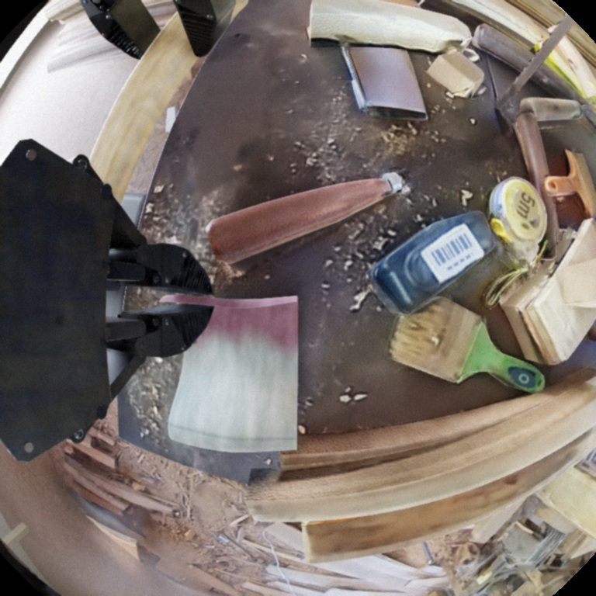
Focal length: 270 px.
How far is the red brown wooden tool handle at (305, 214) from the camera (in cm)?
18.9
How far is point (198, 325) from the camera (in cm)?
15.9
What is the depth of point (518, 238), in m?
0.174
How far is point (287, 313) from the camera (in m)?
0.194
